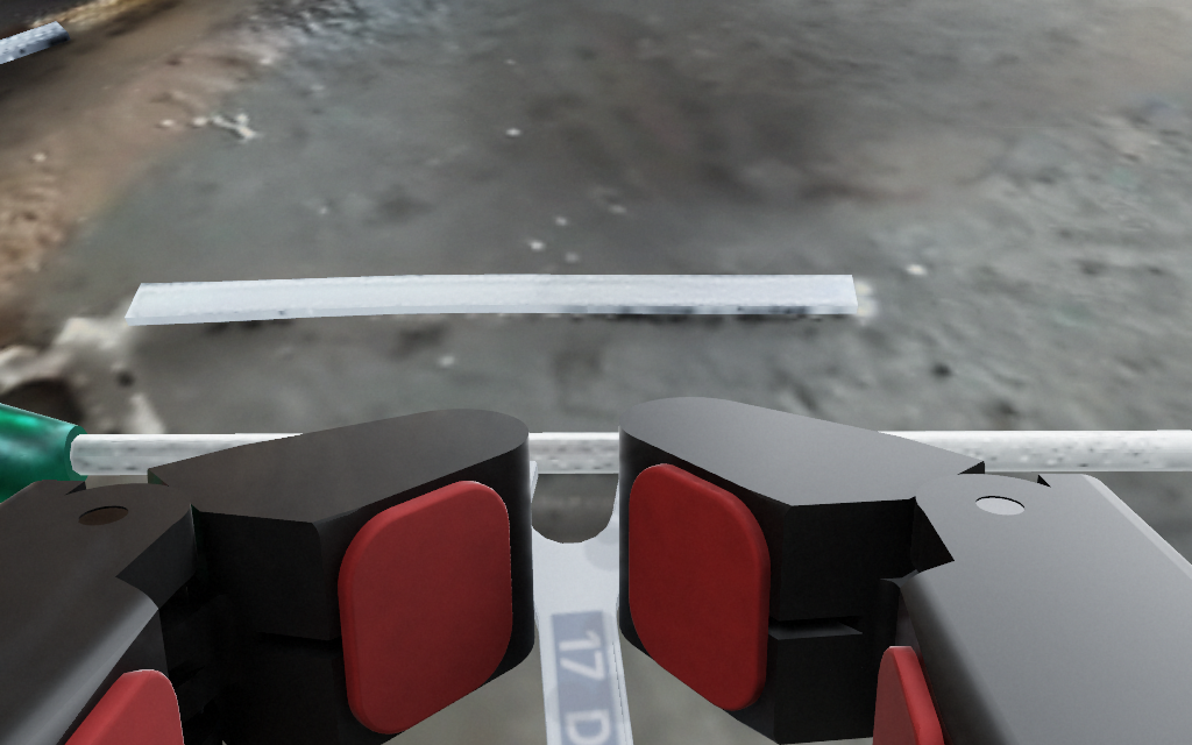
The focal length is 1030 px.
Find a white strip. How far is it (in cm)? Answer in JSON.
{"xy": [808, 298], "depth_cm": 28.6}
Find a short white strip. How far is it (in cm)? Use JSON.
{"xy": [22, 48], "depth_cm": 38.3}
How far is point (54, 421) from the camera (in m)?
0.232
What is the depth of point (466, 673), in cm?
15.7
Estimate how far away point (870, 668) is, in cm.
14.8
